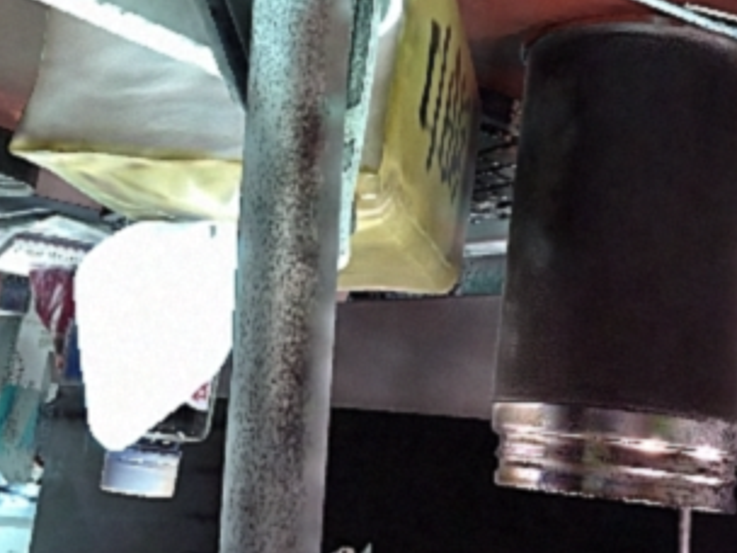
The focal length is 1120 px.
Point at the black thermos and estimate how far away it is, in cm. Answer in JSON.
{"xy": [643, 158], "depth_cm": 34.6}
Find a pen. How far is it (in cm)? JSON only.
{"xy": [260, 445], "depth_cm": 9.9}
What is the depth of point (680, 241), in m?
0.340
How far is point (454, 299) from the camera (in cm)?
52.0
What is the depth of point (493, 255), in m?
0.697
